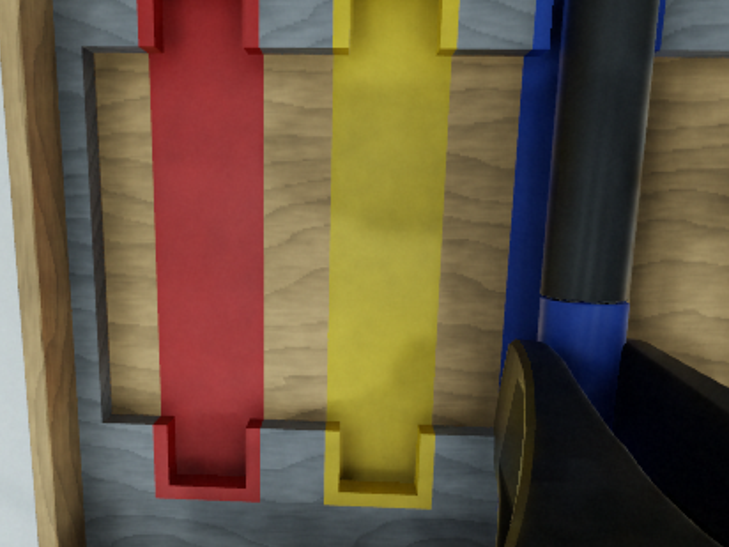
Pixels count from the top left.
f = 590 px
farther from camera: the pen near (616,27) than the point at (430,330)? no
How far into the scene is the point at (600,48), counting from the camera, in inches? It's about 4.1 in away.
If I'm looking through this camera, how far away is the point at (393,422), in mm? 126 mm, roughly.
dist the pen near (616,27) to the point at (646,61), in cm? 0.8 cm or so.
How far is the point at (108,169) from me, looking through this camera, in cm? Around 11.8 cm.
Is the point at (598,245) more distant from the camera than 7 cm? yes
